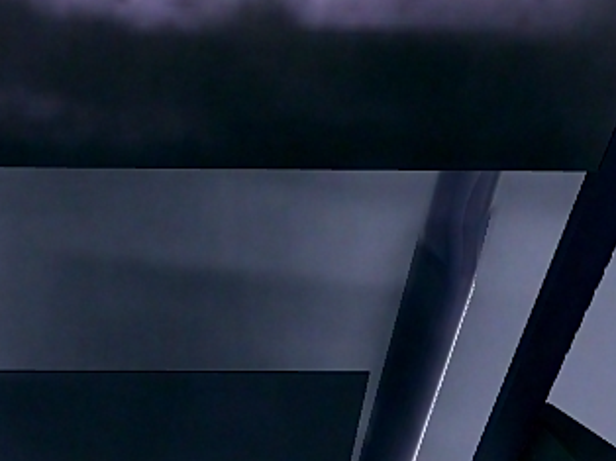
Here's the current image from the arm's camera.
Which has the larger distance to the camera, the spot at (287, 359) or the spot at (277, 40)?
The spot at (287, 359).
Which is closer to the camera if you compare the spot at (359, 277) and the spot at (332, 12)?
The spot at (332, 12).
Which sits in front relative to the camera, the spot at (240, 301) or the spot at (193, 63)?
The spot at (193, 63).
Quick sanity check: the spot at (397, 416) more than 45 centimetres out from the camera?
No.
how far between the spot at (240, 301) and the spot at (397, 416)
In cm, please. Roughly is fine. Say it as you would aloud.
Four centimetres.
